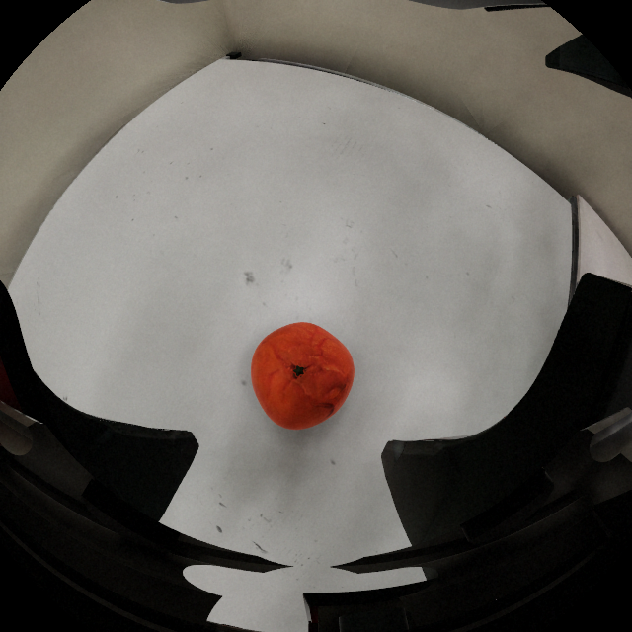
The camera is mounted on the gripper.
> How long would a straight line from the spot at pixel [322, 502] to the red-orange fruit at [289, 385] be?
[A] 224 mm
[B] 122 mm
B
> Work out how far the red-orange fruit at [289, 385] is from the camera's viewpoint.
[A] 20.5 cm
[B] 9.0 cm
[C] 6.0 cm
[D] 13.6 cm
D
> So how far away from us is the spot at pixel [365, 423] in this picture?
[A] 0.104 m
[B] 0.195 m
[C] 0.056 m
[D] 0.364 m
B
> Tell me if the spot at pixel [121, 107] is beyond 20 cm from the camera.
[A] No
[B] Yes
B
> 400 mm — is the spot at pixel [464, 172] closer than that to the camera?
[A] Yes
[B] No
A
